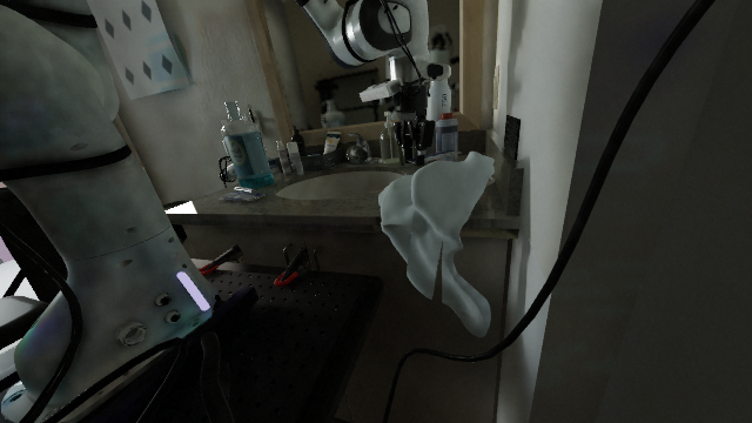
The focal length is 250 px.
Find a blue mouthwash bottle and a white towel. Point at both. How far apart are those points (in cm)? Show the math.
Blue mouthwash bottle: pixel (242, 156), depth ≈ 77.7 cm
White towel: pixel (443, 212), depth ≈ 35.3 cm
Difference across the image ≈ 54.6 cm
Depth difference = 77.7 - 35.3 = 42.4 cm
Distance = √(difference across the image² + depth difference²) = √(54.6² + 42.4²) = 69.1 cm
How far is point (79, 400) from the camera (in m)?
0.215
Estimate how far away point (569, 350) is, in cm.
25.8
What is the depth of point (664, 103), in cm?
16.3
